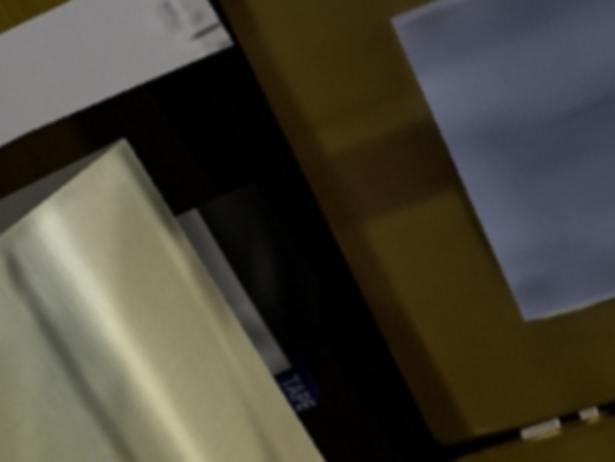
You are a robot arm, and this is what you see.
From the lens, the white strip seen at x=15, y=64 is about 636 millimeters away.
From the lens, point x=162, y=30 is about 603 millimeters away.
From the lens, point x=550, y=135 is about 549 millimeters away.
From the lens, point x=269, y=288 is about 839 millimeters away.
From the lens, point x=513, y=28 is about 522 millimeters away.
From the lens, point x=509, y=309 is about 614 millimeters away.
